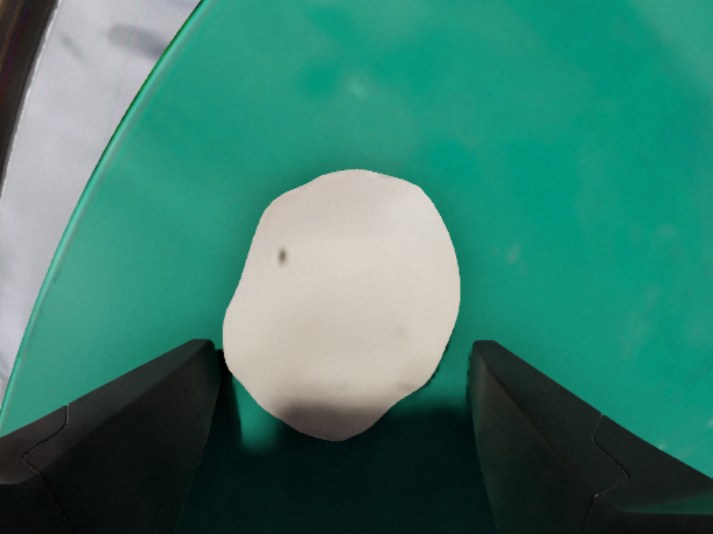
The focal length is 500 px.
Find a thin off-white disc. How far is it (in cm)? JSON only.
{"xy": [306, 302], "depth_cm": 8.5}
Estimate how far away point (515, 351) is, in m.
0.101
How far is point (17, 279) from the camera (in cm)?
9.8
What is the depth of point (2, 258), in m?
0.097
